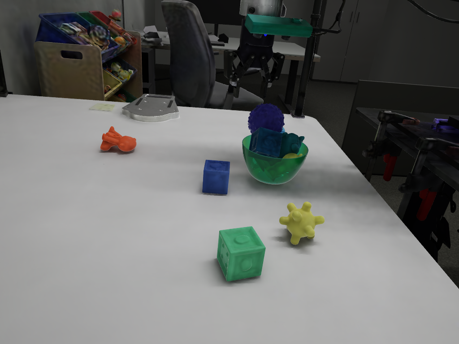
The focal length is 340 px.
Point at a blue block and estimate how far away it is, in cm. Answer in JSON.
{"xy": [216, 184], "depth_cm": 70.3}
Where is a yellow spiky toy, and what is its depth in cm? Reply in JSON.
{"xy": [299, 221], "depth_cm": 56.1}
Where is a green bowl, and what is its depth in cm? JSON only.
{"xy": [267, 170], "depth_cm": 71.7}
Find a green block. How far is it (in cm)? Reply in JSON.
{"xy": [243, 250], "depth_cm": 47.2}
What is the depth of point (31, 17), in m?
1.71
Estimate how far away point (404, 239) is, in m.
0.62
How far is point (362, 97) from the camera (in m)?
2.12
